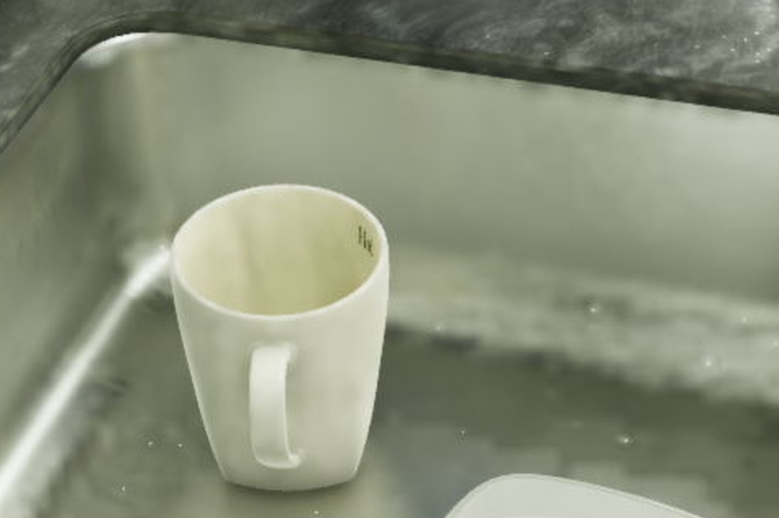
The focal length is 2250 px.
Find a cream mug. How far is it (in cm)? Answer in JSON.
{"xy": [263, 353], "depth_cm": 91.1}
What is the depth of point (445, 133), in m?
1.041
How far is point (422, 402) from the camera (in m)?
1.036
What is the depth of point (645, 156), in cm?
101.2
